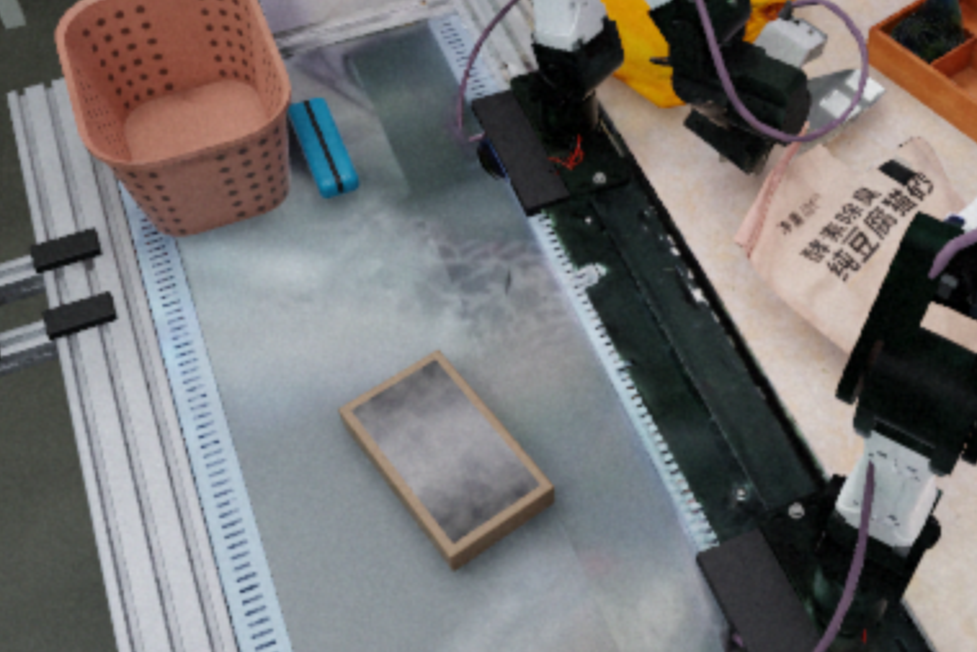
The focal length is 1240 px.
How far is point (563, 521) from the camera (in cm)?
110.7
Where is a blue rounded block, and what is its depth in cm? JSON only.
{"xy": [315, 148], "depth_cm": 134.6}
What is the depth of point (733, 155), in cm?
129.2
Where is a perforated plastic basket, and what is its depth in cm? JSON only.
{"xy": [179, 78], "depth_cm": 141.6}
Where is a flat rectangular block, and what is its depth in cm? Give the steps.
Position in the image: (418, 418)
Edge pixels: (395, 494), (497, 418)
Span in pixels = √((497 - 395)² + (494 - 418)²) = 127 px
Physical span ≈ 11.3 cm
Depth = focal length × physical span / span in pixels = 1240 × 11.3 / 127 = 110.3 cm
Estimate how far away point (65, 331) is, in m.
1.207
